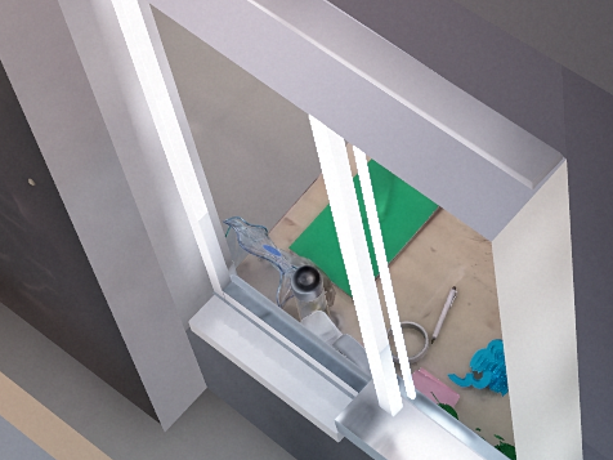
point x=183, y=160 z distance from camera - 12.3 feet
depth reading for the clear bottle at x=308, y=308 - 13.8 feet
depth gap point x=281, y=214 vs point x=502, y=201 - 8.6 feet
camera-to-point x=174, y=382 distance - 16.2 feet
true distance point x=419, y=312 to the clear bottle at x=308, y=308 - 0.8 feet
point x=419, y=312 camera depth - 14.1 feet
